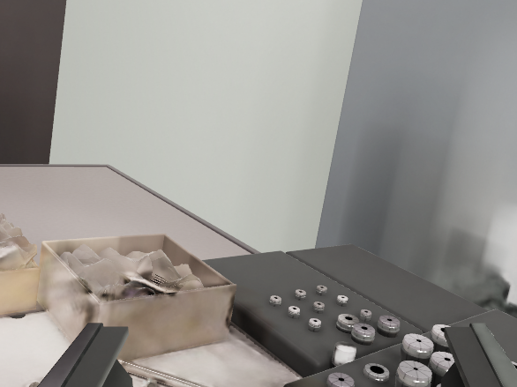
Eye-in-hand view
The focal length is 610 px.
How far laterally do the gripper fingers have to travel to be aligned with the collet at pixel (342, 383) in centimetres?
right by 3.9cm
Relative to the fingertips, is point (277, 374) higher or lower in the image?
lower
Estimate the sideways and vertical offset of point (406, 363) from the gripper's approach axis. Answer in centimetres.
right by 9.3cm, then down by 20.3cm
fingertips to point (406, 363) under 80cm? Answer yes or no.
yes
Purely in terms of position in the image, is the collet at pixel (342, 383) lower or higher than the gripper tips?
lower
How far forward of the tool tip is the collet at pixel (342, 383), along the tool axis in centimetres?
30.0cm
